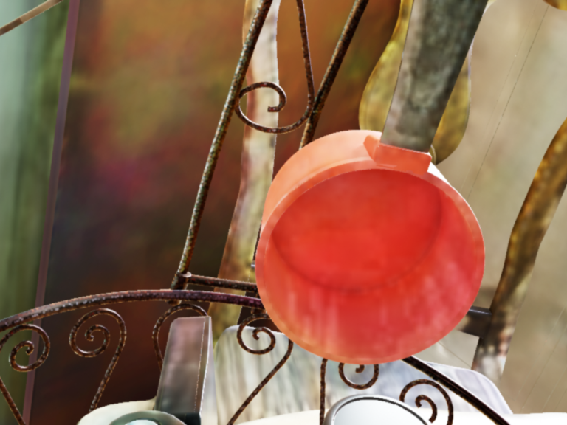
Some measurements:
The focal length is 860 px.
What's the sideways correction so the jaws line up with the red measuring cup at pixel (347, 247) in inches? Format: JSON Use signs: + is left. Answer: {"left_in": 0.2}
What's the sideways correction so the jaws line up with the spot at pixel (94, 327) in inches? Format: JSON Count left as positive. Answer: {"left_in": 4.0}
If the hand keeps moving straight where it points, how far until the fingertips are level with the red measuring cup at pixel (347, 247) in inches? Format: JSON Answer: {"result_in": 2.8}
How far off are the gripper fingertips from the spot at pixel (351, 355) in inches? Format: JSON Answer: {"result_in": 2.0}
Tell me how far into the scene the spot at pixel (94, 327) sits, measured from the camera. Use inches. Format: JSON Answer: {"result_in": 15.8}
